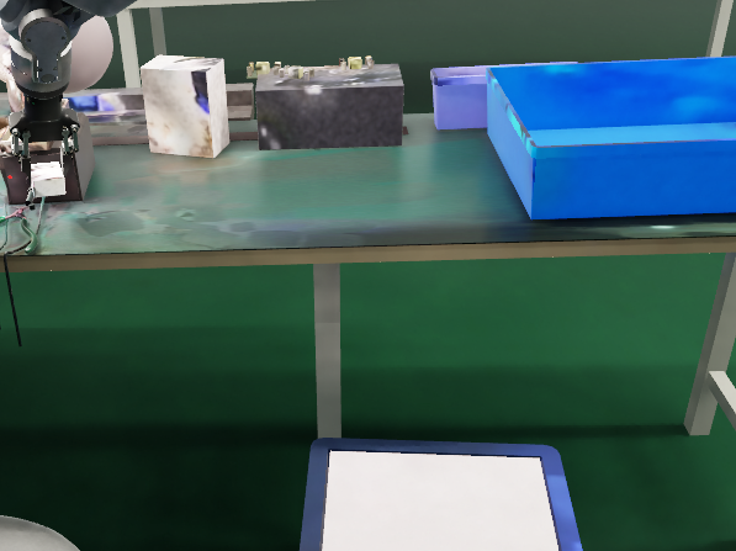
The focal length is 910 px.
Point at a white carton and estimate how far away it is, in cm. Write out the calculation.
Position in the image: (171, 95)
Edges: (181, 56), (189, 156)
Size in pixels = sqrt((189 - 181)**2 + (156 - 56)**2) = 100 px
Actual size ~ 16.4 cm
Distance from the camera = focal length * actual size / size in pixels = 910 * 16.4 / 100 = 149.2 cm
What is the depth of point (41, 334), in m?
2.44
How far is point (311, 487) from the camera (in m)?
1.30
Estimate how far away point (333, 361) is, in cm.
148.5
